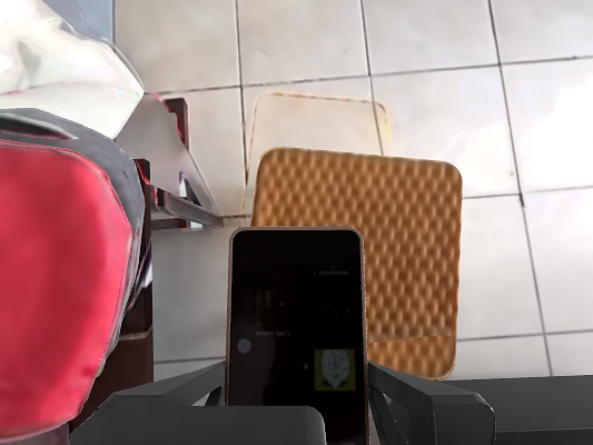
- what is distance of point (63, 365) to the camera
Give it in inches.
- Approx. 11.5 inches
- For this photo, is point (48, 354) or point (102, 161) closer to the camera?
- Point (48, 354)
- Tell me the distance from the camera to point (424, 298). Give it in inches.
- Approx. 13.7 inches
- Compare the depth of point (105, 147) and point (355, 405). Which is farther?
- Point (105, 147)
- What's the range from the camera to point (409, 317) in inches?
- Approx. 13.6 inches
